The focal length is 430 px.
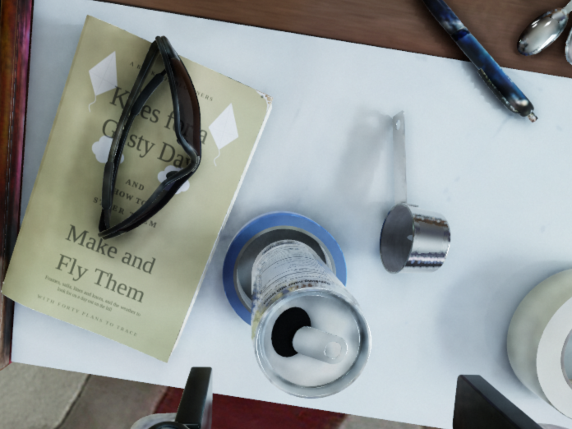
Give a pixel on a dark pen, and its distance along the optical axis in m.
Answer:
[483, 64], 0.341 m

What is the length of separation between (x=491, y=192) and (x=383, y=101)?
11.1 cm

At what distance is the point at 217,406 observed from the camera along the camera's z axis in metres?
0.77

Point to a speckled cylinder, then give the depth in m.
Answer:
[297,297], 0.197 m

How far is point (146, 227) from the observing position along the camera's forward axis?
304 mm

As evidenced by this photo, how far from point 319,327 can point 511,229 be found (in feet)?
0.76

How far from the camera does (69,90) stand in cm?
29.4

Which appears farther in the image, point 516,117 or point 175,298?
point 516,117

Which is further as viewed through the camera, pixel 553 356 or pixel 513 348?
pixel 513 348

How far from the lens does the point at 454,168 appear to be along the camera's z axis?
35.4 cm

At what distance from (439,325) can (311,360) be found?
201mm

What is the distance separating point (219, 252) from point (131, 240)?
0.235 ft

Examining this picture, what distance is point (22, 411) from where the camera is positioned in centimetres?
73.2

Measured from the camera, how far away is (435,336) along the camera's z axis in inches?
14.32

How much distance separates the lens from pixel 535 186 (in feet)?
1.18

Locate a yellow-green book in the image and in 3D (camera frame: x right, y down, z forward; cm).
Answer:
(110, 288), at (-13.1, 5.6, 30.5)

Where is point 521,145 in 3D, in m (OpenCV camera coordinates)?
(0.177, -0.050, 0.357)

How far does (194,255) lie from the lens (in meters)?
0.31

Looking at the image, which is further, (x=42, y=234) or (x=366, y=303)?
(x=366, y=303)

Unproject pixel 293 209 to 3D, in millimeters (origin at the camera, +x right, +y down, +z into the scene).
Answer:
(4, -2, 346)
